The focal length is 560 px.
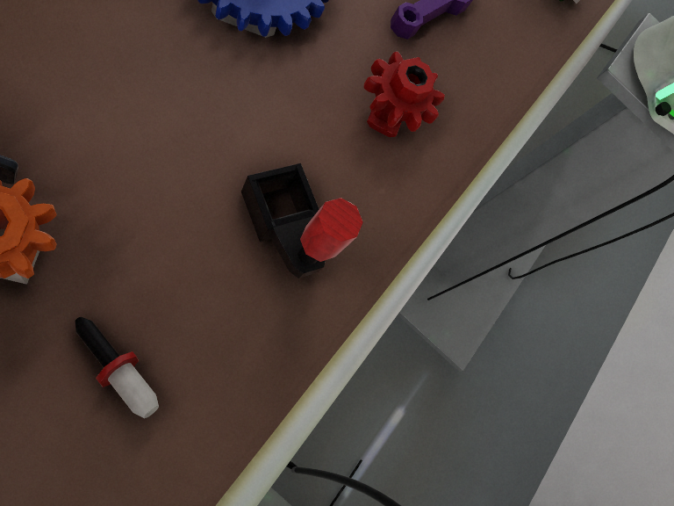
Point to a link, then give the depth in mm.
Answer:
[406,20], 433 mm

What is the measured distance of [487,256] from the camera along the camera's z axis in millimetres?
1101

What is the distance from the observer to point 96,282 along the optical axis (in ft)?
1.052

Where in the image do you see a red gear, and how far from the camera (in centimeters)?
[415, 84], 37.0 centimeters

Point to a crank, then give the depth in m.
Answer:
(297, 244), 0.339 m

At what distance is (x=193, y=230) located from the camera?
348 mm

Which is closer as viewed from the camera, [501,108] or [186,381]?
[186,381]

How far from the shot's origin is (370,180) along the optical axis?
1.309 ft

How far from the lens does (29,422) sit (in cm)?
29.0

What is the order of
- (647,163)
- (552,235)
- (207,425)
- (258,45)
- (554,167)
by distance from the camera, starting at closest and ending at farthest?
(207,425), (258,45), (647,163), (554,167), (552,235)

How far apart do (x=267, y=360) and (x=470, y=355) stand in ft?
3.099

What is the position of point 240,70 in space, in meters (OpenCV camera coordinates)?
(-0.067, -0.127, 0.392)

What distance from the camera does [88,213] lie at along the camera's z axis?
1.085ft

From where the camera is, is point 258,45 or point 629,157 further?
point 629,157

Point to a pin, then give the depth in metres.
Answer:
(133,398), 0.289 metres

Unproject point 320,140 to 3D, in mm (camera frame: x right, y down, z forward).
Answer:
(-11, -78, 395)

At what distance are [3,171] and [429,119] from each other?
0.853 feet

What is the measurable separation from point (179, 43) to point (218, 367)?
21.9 cm

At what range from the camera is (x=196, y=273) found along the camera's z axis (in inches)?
13.40

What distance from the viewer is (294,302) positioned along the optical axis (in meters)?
0.355

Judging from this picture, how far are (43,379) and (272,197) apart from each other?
170 millimetres
